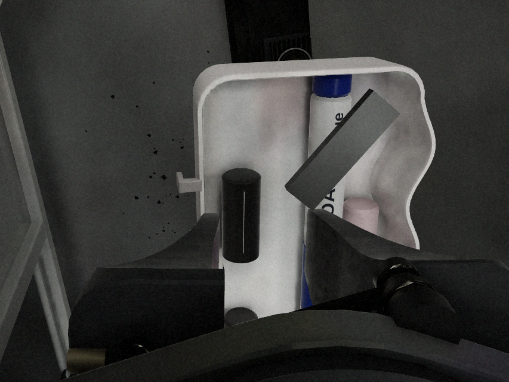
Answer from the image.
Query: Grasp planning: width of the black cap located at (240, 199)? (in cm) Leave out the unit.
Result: 1.5
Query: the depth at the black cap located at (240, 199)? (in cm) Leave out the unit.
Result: 21.9
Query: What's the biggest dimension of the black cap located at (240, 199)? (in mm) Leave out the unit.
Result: 39
